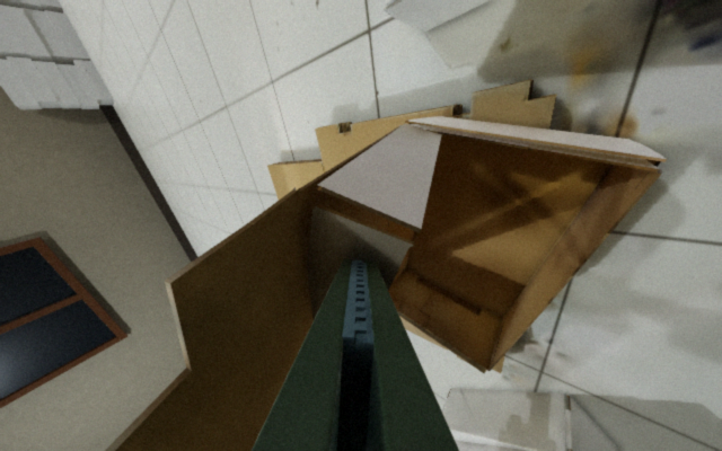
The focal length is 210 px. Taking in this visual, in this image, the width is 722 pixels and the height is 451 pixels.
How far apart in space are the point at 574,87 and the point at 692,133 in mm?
108

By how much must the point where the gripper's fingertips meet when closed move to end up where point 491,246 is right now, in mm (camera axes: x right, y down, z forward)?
(196, 6, 234)

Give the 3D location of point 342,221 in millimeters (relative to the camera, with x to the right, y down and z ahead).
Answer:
(-7, -1, 74)

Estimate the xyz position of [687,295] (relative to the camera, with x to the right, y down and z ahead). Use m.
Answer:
(0.382, 0.083, 0.246)

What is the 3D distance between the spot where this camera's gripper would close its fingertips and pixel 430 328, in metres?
0.31

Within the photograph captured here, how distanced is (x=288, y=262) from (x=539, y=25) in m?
0.36

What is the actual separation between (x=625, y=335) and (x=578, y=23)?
15.85 inches

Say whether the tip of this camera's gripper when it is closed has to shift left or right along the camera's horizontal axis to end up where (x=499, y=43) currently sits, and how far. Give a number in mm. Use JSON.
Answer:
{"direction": "right", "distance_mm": 170}

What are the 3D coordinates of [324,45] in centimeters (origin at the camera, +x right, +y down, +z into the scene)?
(-7.0, -34.2, 40.0)

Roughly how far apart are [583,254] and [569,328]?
0.26m

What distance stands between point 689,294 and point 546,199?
0.20 meters

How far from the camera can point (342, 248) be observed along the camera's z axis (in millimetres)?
80

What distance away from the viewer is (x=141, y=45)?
96.1cm

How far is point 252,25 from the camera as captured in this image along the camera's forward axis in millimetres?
493

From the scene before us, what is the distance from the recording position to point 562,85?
239 mm

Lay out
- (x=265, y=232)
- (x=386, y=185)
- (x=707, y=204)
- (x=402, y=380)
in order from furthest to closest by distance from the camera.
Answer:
1. (x=707, y=204)
2. (x=386, y=185)
3. (x=265, y=232)
4. (x=402, y=380)

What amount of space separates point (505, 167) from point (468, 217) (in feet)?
0.27

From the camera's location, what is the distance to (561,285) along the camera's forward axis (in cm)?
19.2

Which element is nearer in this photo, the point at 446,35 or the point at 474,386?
the point at 446,35

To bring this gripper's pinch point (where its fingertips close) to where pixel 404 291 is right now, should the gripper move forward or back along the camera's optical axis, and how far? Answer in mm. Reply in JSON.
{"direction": "forward", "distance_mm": 311}

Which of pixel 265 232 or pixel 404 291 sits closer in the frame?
pixel 265 232

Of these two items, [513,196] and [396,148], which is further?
[513,196]

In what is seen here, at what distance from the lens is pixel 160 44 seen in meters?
0.83

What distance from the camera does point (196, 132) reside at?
3.225 ft

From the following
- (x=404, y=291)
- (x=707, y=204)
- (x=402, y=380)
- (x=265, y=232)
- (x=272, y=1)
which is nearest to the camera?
(x=402, y=380)

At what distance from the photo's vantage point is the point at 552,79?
0.24 m

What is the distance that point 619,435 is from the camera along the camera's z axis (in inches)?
14.21
